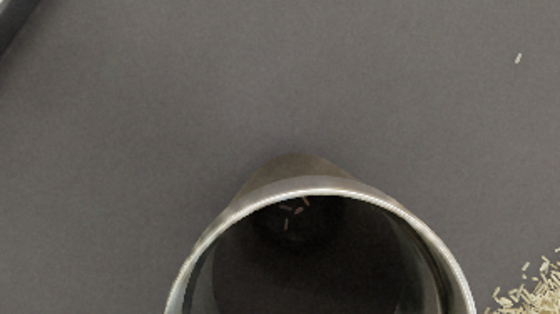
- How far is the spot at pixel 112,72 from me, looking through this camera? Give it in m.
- ~0.225m
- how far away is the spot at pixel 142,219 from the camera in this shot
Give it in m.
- ~0.237m
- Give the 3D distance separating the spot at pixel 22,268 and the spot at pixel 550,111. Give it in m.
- ~0.327m
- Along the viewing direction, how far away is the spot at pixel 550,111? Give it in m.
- ~0.227m
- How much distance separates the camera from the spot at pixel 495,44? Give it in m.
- ~0.222m
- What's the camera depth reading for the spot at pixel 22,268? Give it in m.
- ~0.241m
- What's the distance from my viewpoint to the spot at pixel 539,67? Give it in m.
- ~0.224m
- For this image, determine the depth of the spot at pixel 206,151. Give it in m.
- ~0.231m
